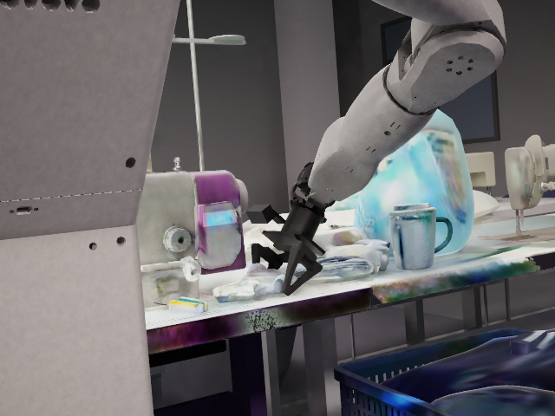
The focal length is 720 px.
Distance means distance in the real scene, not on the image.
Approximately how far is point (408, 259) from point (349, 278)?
15.1 centimetres

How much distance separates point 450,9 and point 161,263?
60.3 centimetres

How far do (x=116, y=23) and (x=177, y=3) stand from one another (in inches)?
1.68

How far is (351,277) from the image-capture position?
4.232 feet

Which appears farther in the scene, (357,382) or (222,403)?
(222,403)

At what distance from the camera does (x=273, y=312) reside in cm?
112.2

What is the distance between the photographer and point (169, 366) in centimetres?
262.6

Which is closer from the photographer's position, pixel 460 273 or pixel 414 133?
pixel 414 133

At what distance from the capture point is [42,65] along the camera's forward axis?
0.455m

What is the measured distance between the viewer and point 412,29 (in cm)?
94.8

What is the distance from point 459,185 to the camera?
153.3 cm

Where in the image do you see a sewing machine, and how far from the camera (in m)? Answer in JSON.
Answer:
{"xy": [540, 161], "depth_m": 1.701}

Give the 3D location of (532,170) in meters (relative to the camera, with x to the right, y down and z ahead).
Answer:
(0.603, -0.089, 1.706)

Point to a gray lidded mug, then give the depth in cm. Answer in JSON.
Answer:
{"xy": [410, 237], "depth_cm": 136.4}

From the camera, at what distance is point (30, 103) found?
467 millimetres

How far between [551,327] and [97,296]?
5.589 ft

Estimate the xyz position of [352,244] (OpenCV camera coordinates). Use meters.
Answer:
(0.148, 0.073, 1.428)

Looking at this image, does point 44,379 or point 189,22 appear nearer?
point 44,379

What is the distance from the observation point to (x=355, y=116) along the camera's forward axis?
108.5cm
